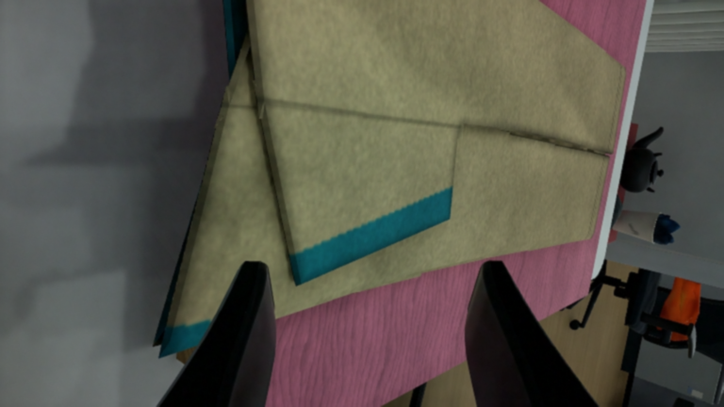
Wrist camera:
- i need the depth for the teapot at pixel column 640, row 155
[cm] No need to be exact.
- around 141 cm
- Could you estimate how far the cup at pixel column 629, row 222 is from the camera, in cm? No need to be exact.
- around 147 cm
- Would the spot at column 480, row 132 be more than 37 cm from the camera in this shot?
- no
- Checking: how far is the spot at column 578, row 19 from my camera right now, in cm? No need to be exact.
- around 38 cm
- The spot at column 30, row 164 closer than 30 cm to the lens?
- yes
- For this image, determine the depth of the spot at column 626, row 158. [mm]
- around 1431 mm
